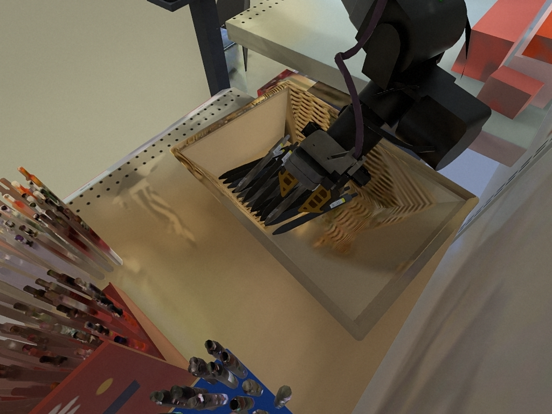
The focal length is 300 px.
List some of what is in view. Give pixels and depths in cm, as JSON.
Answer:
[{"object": "black pen", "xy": [294, 224], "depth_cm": 42.4}, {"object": "small red box", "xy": [510, 96], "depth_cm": 35.6}, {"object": "grey pen", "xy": [276, 212], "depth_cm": 42.4}]

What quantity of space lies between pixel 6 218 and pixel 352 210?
40.8cm

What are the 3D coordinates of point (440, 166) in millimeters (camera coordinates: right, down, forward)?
(173, -43, 316)

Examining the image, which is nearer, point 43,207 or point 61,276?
point 61,276

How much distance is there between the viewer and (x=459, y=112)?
0.896 feet

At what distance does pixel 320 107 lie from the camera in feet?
1.496

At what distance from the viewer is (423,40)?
10.07 inches

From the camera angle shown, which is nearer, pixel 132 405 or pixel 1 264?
pixel 132 405

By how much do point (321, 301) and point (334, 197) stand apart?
13.0cm

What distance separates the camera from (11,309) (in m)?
0.312

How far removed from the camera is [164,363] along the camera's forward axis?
0.240 metres

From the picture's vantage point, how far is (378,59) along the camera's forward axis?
28.6 cm

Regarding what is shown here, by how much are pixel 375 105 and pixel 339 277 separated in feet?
0.650

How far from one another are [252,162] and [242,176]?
0.097ft

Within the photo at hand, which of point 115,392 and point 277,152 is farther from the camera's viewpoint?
point 277,152

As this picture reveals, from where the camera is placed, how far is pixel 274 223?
42.9 cm

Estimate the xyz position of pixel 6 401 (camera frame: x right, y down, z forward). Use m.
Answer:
(-0.223, 0.161, 0.249)

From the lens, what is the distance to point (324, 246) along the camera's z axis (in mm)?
416
